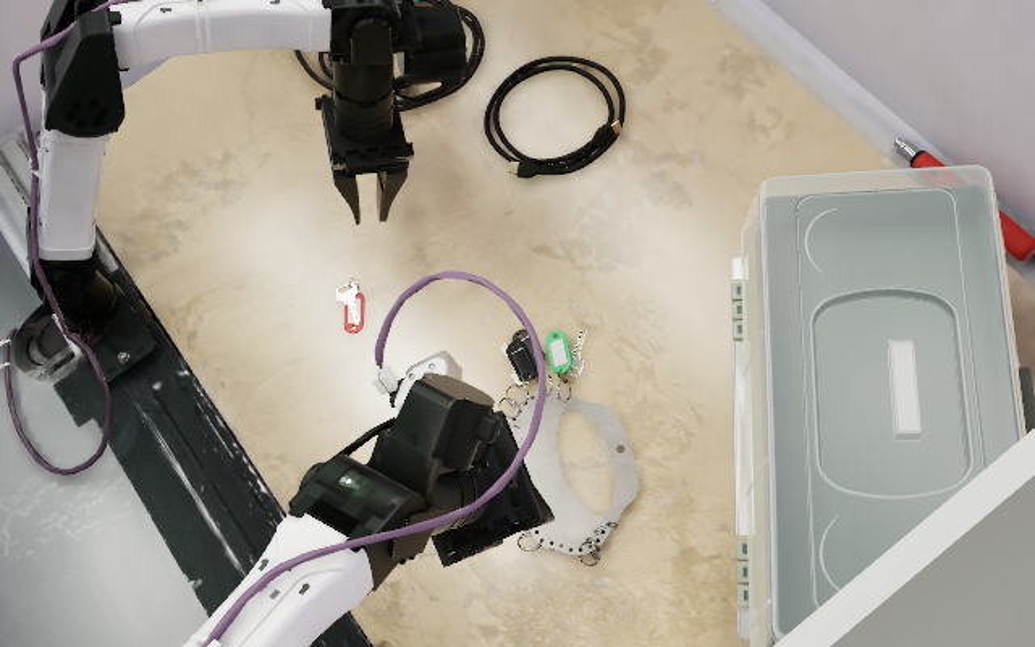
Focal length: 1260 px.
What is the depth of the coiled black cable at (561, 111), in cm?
141.4
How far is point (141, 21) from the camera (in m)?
1.03
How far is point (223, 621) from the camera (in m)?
0.78
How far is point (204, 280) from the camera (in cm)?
139.5
